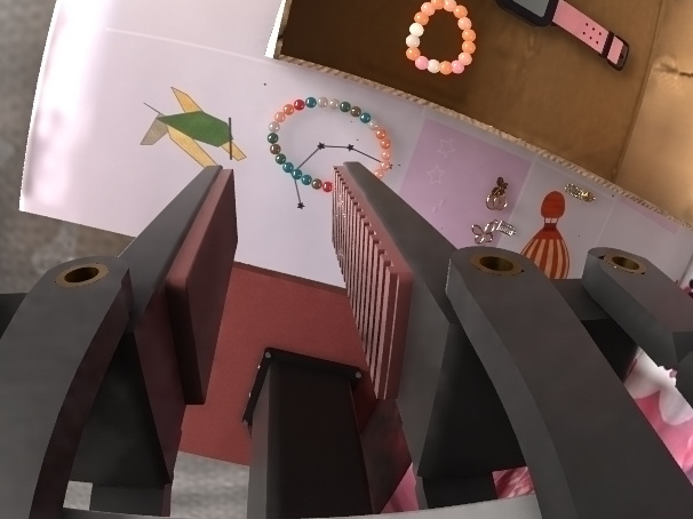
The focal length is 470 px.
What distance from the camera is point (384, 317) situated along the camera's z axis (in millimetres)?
64

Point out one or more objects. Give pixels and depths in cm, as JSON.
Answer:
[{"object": "multicolour bead bracelet", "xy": [305, 178], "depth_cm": 31.9}]

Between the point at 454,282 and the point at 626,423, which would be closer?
the point at 626,423

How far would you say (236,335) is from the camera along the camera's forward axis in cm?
81.4

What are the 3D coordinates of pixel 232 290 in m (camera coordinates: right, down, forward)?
(-0.195, 0.053, 0.778)

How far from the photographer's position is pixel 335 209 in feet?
0.395

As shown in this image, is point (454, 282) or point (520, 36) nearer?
point (454, 282)

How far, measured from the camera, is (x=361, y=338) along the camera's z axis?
0.274ft

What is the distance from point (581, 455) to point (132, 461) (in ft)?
0.160

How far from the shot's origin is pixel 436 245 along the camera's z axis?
0.223 feet

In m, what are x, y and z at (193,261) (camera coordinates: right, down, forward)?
(-0.021, 0.000, 0.062)

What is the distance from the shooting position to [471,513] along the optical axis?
0.084 feet

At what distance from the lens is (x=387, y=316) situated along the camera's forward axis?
0.063m

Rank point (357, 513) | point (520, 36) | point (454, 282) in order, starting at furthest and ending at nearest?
point (357, 513)
point (520, 36)
point (454, 282)

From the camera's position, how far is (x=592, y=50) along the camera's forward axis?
0.310 m

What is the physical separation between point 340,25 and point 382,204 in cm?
24.6

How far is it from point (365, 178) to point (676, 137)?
323mm

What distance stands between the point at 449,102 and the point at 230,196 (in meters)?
0.249
